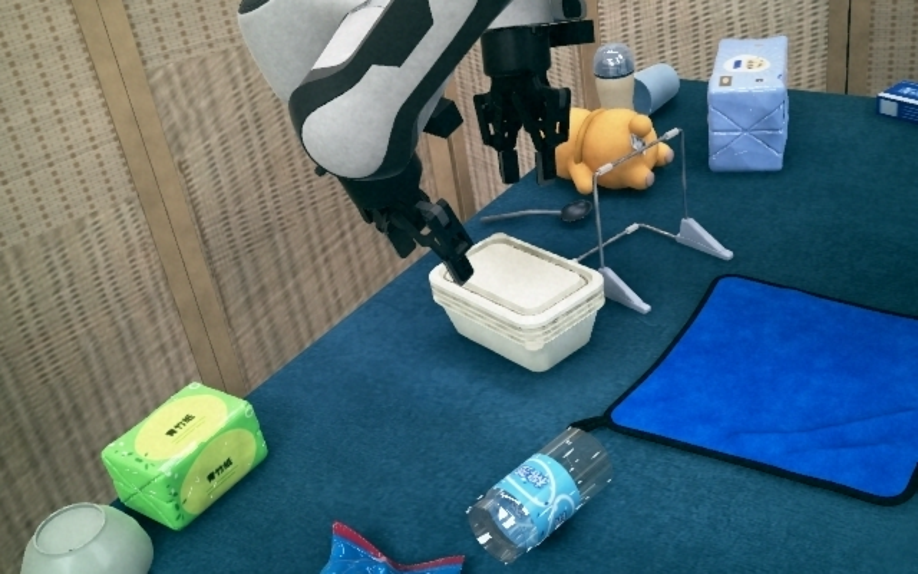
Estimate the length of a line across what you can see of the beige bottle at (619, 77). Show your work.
Real span ≈ 5.4 cm
Opposite edges: (596, 77), (633, 77)
Span in pixels = 633 - 596 = 37 px
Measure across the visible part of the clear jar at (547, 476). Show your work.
Real span ≈ 6.0 cm
Opposite edges: (531, 456), (575, 512)
Span in pixels = sqrt((575 - 531)^2 + (512 - 456)^2) = 71 px
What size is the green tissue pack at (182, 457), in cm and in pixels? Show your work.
Real span ≈ 15.3 cm
Opposite edges: (124, 502), (252, 405)
Span in pixels = sqrt((252 - 124)^2 + (502 - 405)^2) = 161 px
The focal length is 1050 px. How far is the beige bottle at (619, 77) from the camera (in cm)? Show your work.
Distance from the camera = focal length * real span / span in pixels = 1050 * 5.4 / 37 = 153.2 cm
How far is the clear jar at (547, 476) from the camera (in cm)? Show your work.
Distance from the camera = focal length * real span / span in pixels = 1050 * 6.0 / 71 = 88.7 cm
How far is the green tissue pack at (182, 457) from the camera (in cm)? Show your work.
Distance from the camera = focal length * real span / span in pixels = 1050 * 15.3 / 161 = 99.8 cm
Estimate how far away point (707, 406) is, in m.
1.01
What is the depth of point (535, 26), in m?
1.12
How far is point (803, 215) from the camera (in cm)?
130.1
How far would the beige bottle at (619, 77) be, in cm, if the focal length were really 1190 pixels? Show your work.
Distance from the camera = focal length * real span / span in pixels = 1190 * 5.4 / 37 = 173.7 cm
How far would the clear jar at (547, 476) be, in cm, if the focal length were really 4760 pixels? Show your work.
Distance from the camera = focal length * real span / span in pixels = 4760 * 6.0 / 71 = 402.3 cm
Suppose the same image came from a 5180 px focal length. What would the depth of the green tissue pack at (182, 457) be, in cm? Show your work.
Distance from the camera = focal length * real span / span in pixels = 5180 * 15.3 / 161 = 492.3 cm
